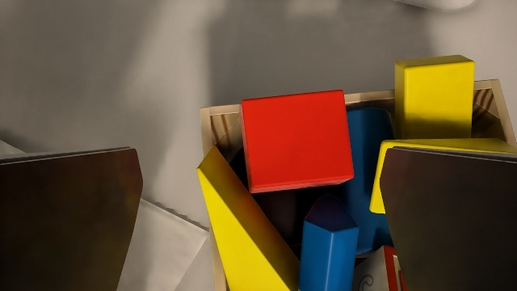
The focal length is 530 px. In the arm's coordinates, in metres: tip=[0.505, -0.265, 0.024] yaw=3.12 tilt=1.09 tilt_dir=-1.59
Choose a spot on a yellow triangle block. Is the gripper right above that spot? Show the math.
Yellow triangle block: at (239, 218)
Where the gripper would land: (261, 233)
Error right in the picture ≈ -0.008 m
Error up in the picture ≈ 0.004 m
Picture right, in the arm's axes = (cos(yaw), sin(yaw)) = (cos(3.12), sin(3.12)) = (-1.000, 0.022)
Picture up, in the arm's axes = (-sin(yaw), cos(yaw)) = (-0.022, -1.000)
Move = error right · picture right + error up · picture up = -0.008 · (-1.000, 0.022) + 0.004 · (-0.022, -1.000) = (0.008, -0.004) m
Target = tip + move = (0.505, -0.265) + (0.008, -0.004) = (0.513, -0.269) m
Distance to move = √(0.008² + (-0.004)²) = 0.009 m
Lined up (within 0.02 m)? 0.009 < 0.02, so yes
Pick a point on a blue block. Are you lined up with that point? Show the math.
Blue block: at (332, 229)
Where the gripper would land: (261, 233)
Error right in the picture ≈ 0.026 m
Error up in the picture ≈ 0.000 m
Picture right, in the arm's axes = (cos(yaw), sin(yaw)) = (cos(3.12), sin(3.12)) = (-1.000, 0.022)
Picture up, in the arm's axes = (-sin(yaw), cos(yaw)) = (-0.022, -1.000)
Move = error right · picture right + error up · picture up = 0.026 · (-1.000, 0.022) + 0.000 · (-0.022, -1.000) = (-0.026, 0.001) m
Target = tip + move = (0.505, -0.265) + (-0.026, 0.001) = (0.479, -0.264) m
Distance to move = √((-0.026)² + 0.001²) = 0.026 m
Lined up (within 0.02 m)? 0.026 ≥ 0.02, so no
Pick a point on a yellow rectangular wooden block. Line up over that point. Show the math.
Yellow rectangular wooden block: at (429, 113)
Where the gripper would land: (261, 233)
Error right in the picture ≈ 0.070 m
Error up in the picture ≈ 0.049 m
Picture right, in the arm's axes = (cos(yaw), sin(yaw)) = (cos(3.12), sin(3.12)) = (-1.000, 0.022)
Picture up, in the arm's axes = (-sin(yaw), cos(yaw)) = (-0.022, -1.000)
Move = error right · picture right + error up · picture up = 0.070 · (-1.000, 0.022) + 0.049 · (-0.022, -1.000) = (-0.071, -0.047) m
Target = tip + move = (0.505, -0.265) + (-0.071, -0.047) = (0.434, -0.312) m
Distance to move = √((-0.071)² + (-0.047)²) = 0.085 m
Lined up to begin with (within 0.02 m)? 0.085 ≥ 0.02, so no
